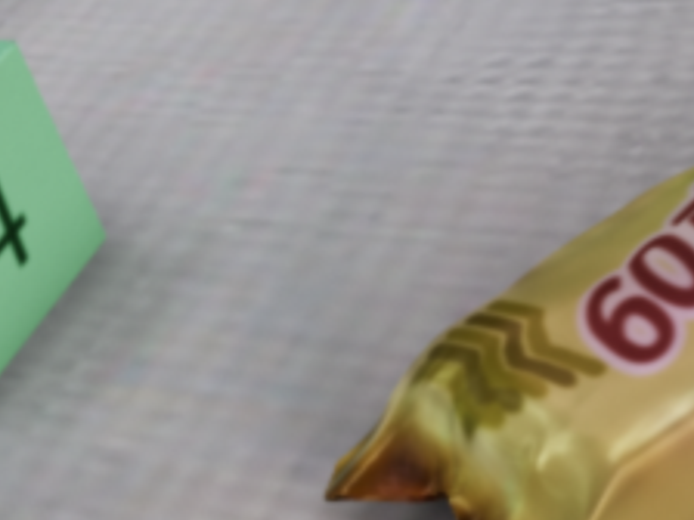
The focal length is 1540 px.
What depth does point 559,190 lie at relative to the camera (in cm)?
38.9

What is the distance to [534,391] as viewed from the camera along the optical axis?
0.948 ft

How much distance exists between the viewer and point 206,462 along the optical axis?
13.73 inches

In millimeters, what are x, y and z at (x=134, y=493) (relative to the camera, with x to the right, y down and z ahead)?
(-48, 53, 347)

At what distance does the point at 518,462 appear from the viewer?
0.28 meters

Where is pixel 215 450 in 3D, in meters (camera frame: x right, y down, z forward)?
(-0.030, 0.044, 0.351)

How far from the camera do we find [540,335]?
300mm

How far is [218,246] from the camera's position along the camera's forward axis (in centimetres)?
40.7

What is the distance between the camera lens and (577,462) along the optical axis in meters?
0.28

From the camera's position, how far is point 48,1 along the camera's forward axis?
531mm

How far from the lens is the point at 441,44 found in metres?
0.45

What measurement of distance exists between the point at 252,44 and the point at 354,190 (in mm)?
88

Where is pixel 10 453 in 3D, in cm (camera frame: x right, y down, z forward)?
(-8.1, 4.6, 36.7)
